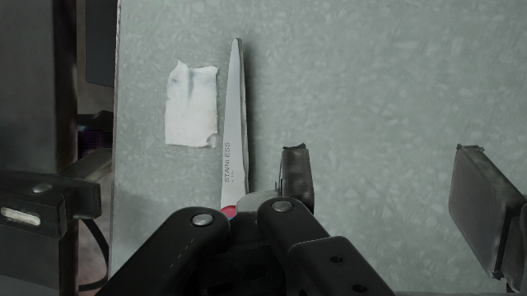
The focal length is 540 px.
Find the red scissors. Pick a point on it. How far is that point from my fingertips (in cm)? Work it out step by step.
Where the fingertips would meet: pixel (378, 175), depth ≈ 17.3 cm
Red scissors: pixel (232, 125), depth ≈ 24.1 cm
Ahead = object depth − fingertip depth = 24.1 − 17.3 = 6.8 cm
Right of the fingertips ≈ -5.1 cm
Down from the fingertips ≈ -1.9 cm
Straight-line distance = √(ahead² + right² + down²) = √(6.8² + (-5.1)² + (-1.9)²) = 8.7 cm
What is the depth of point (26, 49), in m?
0.25
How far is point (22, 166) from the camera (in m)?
0.28
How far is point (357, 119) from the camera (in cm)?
23.4
